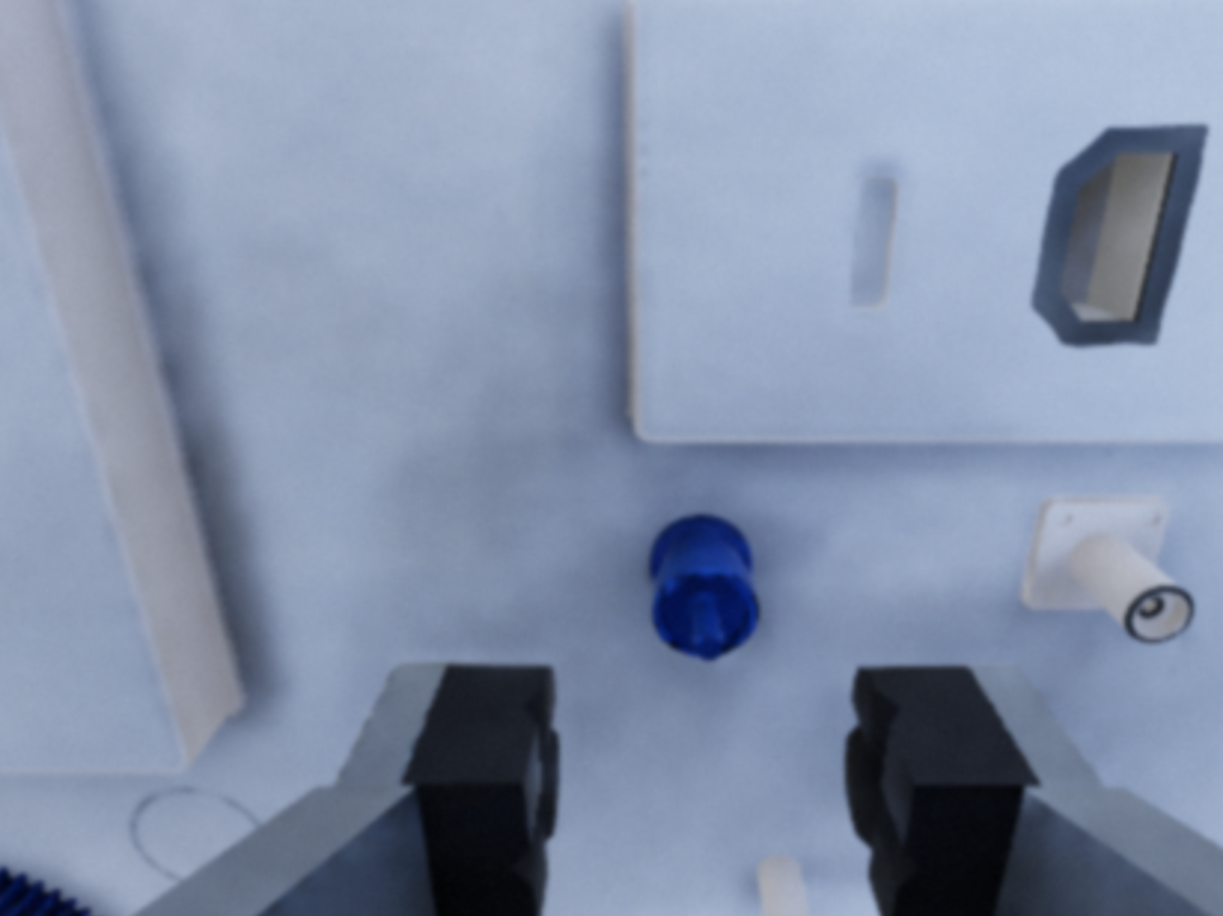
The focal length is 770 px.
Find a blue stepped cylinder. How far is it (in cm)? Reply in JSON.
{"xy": [706, 623], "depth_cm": 9.3}
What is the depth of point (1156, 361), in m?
0.092
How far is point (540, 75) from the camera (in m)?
0.088
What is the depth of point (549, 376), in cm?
10.1
